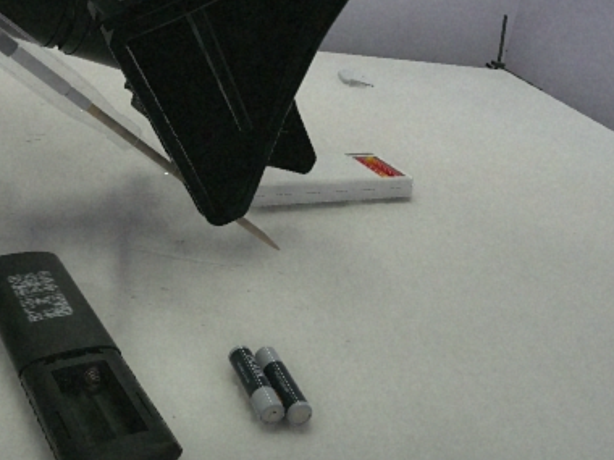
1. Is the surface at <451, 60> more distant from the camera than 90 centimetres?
Yes.
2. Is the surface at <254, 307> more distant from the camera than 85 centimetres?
No.
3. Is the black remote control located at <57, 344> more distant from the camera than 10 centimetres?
Yes.
